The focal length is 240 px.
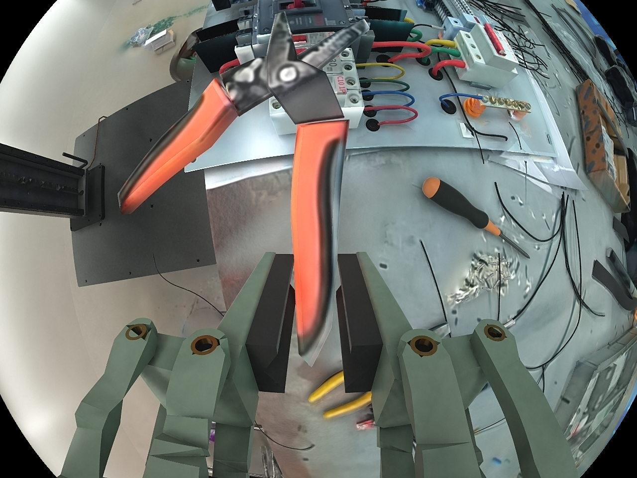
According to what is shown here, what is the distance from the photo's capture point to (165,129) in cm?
51.3

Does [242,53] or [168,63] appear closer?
[242,53]

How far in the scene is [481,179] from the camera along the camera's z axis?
0.780ft

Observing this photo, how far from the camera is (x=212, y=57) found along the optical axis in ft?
0.64

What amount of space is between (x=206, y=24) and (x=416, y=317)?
18.58 inches

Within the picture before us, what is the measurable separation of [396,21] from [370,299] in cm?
26.6

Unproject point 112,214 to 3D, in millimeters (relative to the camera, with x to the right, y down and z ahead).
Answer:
(-578, -68, 510)

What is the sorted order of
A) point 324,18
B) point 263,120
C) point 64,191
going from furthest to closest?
point 64,191 → point 263,120 → point 324,18

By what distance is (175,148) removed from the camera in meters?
0.09

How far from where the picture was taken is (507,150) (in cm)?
22.5

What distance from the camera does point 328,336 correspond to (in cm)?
23.5

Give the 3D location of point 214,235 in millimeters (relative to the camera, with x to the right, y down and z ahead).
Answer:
(-107, -4, 235)

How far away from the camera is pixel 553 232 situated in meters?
0.24

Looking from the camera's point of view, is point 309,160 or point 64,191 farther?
point 64,191

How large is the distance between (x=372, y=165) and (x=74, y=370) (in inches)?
79.80

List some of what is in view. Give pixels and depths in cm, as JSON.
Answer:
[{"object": "yellow handled pliers", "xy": [329, 415], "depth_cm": 22.3}]

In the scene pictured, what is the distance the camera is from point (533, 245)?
0.24 meters

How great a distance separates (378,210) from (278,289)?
183 mm
